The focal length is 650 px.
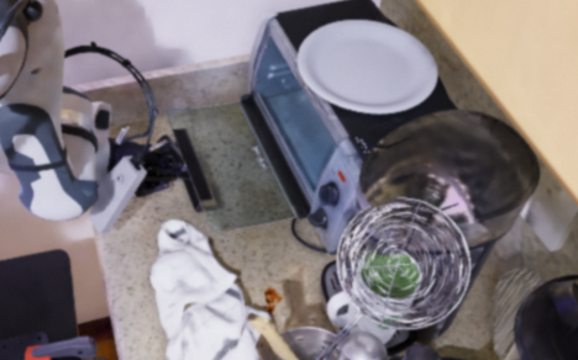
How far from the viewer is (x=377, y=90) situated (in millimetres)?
1015

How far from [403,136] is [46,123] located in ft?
1.374

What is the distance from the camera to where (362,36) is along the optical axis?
109.2 cm

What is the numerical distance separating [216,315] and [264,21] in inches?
19.85

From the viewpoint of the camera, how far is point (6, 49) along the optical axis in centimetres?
47.5

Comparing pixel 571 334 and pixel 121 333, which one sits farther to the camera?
pixel 121 333

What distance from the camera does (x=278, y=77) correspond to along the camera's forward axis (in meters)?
1.211

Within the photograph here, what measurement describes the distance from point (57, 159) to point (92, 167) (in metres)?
0.117

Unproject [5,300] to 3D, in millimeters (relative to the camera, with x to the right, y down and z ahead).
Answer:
(-457, 194, 1041)

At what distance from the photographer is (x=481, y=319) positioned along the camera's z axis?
1025 mm

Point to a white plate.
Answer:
(398, 68)

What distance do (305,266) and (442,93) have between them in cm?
34.9

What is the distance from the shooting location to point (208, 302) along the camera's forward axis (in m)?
0.959

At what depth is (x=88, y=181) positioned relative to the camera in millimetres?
833

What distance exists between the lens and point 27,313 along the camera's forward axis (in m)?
1.030

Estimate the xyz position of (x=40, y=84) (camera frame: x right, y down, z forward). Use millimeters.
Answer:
(-256, -98, 658)

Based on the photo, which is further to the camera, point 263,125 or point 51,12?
point 263,125

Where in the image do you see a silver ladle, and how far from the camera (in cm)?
(358, 344), 75.1 cm

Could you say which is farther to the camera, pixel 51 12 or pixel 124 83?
pixel 124 83
